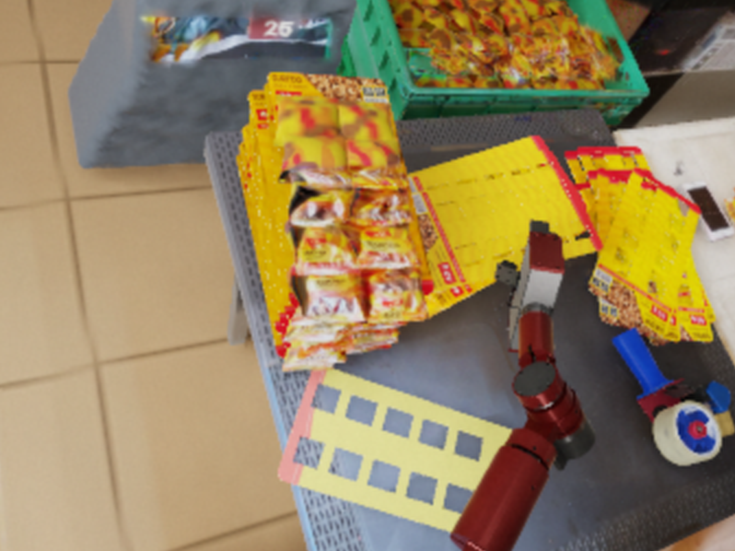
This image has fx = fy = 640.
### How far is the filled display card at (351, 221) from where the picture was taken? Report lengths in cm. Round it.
Estimated at 78 cm.

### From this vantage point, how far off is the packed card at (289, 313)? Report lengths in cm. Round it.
Somewhere near 79 cm.

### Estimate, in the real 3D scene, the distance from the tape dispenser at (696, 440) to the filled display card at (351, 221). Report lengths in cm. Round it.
The distance is about 64 cm.

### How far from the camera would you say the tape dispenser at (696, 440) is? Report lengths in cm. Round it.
That's 94 cm.

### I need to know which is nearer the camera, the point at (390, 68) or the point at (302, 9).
the point at (390, 68)

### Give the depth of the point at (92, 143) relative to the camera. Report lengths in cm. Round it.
168 cm or so.

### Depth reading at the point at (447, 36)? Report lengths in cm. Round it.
Looks like 138 cm.

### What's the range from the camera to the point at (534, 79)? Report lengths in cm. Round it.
It's about 140 cm away.

